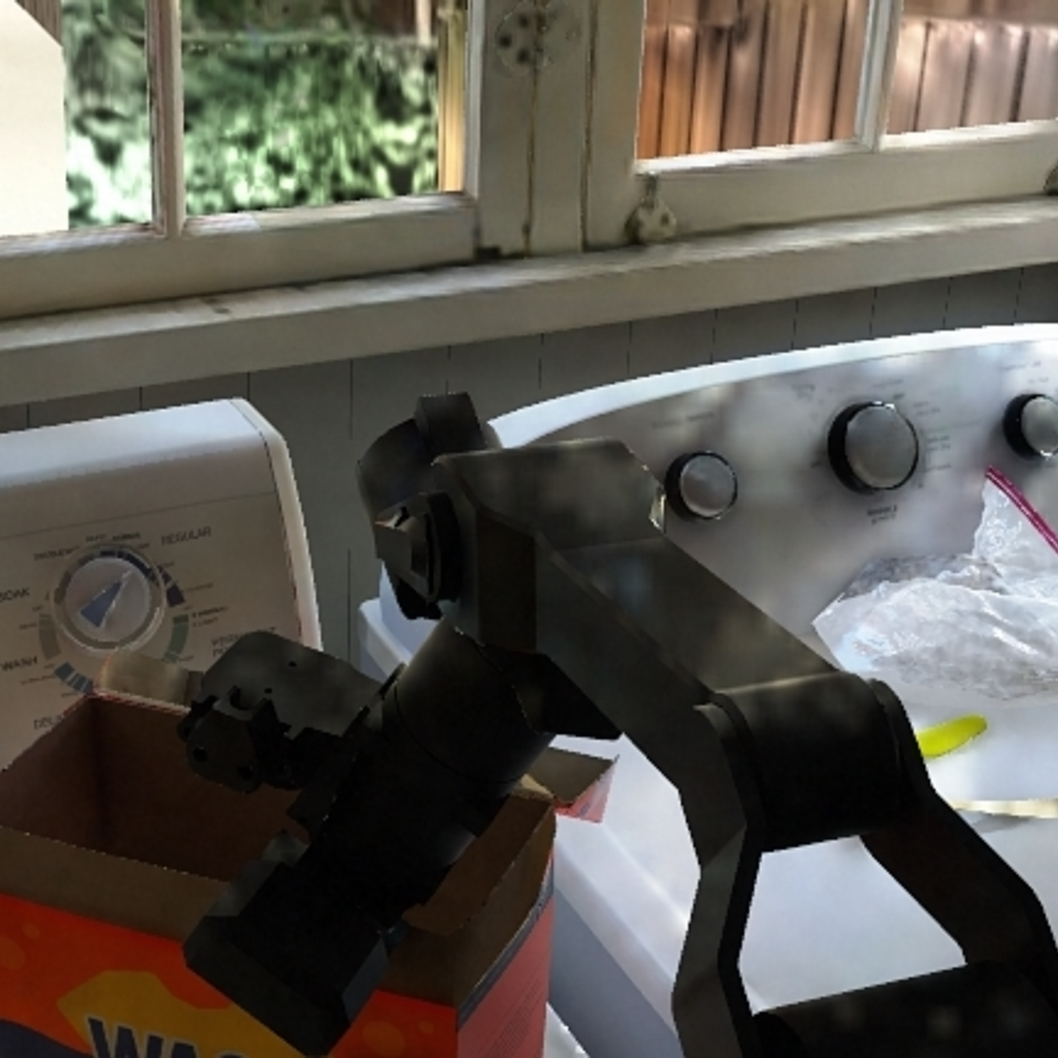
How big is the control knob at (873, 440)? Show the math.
Actual span ≈ 7.1 cm
Endpoints: (873, 401), (873, 497)
Span in the image = 497 − 401 = 96 px
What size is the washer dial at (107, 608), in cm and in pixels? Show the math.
Actual span ≈ 5.2 cm
Endpoints: (107, 556), (107, 641)
Span in the image = 641 − 556 = 85 px
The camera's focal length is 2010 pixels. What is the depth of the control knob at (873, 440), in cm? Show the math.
Distance from the camera = focal length × actual span ÷ span in the image = 2010 × 7.1 ÷ 96 = 148.7 cm
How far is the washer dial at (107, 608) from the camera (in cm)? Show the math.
Distance from the camera = focal length × actual span ÷ span in the image = 2010 × 5.2 ÷ 85 = 123.0 cm
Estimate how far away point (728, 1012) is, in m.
0.44
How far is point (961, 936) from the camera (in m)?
0.49
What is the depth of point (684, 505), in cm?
141.1
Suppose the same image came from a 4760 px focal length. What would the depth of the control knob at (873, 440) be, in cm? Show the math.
Distance from the camera = focal length × actual span ÷ span in the image = 4760 × 7.1 ÷ 96 = 352.0 cm
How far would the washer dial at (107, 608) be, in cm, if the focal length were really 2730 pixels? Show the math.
Distance from the camera = focal length × actual span ÷ span in the image = 2730 × 5.2 ÷ 85 = 167.0 cm
